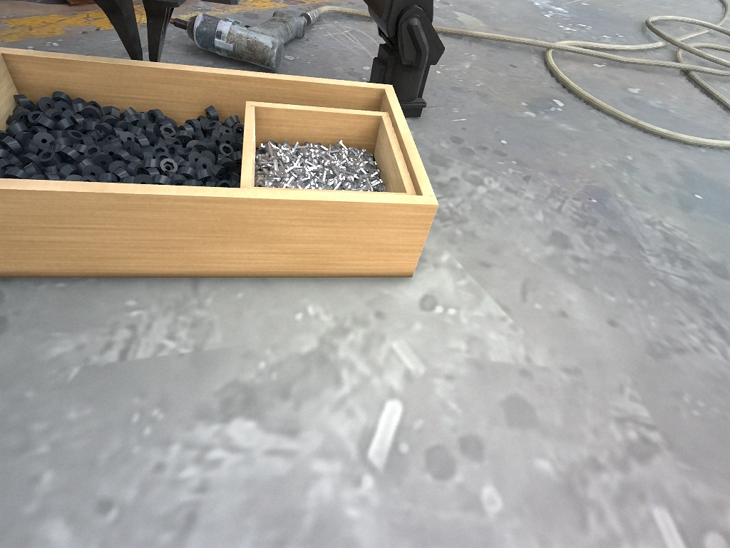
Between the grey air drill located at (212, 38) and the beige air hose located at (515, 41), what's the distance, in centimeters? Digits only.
56.4
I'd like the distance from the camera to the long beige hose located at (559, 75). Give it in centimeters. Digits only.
77.1
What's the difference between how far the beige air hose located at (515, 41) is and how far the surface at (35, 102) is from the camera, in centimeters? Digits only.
42.5
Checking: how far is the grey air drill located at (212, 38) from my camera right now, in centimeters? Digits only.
59.3
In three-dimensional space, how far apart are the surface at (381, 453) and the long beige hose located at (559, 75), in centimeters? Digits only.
74.7
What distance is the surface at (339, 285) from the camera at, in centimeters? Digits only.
37.9
